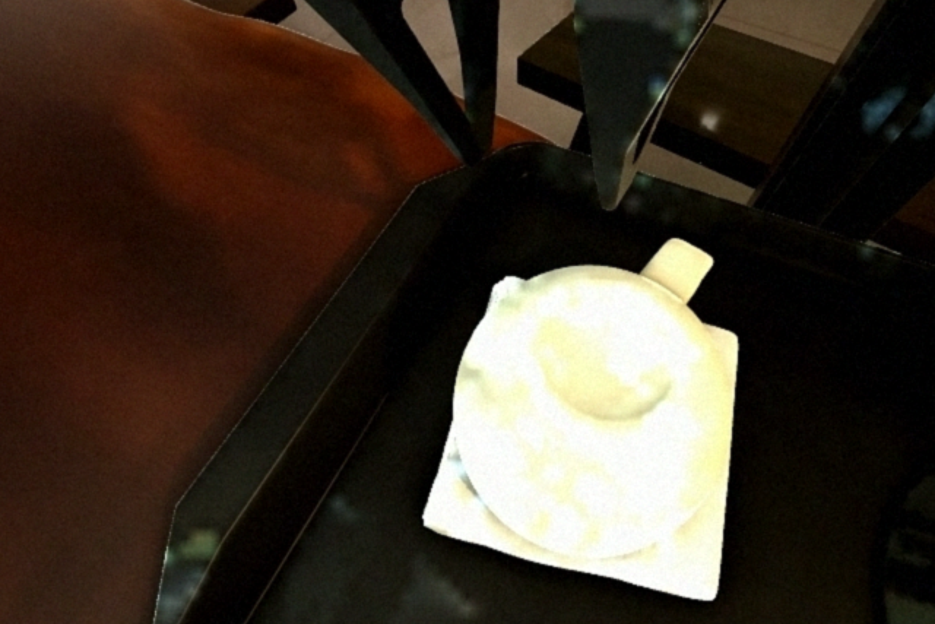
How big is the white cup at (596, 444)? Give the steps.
Actual span ≈ 9.3 cm
Endpoints: (572, 266), (612, 556)
Span in pixels = √((612 - 572)² + (556 - 266)²) = 293 px
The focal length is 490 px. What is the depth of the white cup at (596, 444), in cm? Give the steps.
Distance from the camera = focal length × actual span / span in pixels = 490 × 9.3 / 293 = 15.6 cm
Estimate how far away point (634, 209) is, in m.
0.271
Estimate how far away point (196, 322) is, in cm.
25.3
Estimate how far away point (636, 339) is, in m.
0.148
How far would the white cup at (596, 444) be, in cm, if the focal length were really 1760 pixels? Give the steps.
Distance from the camera = focal length × actual span / span in pixels = 1760 × 9.3 / 293 = 55.9 cm
